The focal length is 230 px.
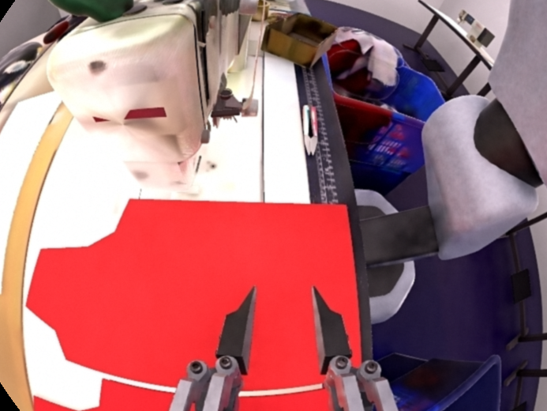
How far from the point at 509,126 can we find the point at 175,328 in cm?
41.8

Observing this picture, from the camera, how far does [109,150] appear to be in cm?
12.3

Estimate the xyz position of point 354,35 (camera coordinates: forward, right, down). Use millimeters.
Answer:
(681, 299, -650)

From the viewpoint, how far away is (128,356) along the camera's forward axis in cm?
18.9

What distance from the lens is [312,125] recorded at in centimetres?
34.0

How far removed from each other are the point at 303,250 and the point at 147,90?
231 mm

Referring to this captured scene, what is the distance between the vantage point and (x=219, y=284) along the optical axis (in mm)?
241

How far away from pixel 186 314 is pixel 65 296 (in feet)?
0.570

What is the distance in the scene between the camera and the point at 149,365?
191 millimetres

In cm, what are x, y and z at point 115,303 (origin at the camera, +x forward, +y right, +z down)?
(21.1, -18.5, 11.4)

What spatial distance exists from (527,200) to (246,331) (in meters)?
0.294

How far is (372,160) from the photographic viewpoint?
0.838 m

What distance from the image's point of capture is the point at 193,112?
0.115m

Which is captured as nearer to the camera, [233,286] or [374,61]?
[233,286]

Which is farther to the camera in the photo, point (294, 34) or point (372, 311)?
point (372, 311)

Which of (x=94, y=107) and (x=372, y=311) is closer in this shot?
(x=94, y=107)

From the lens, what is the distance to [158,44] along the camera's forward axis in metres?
0.067
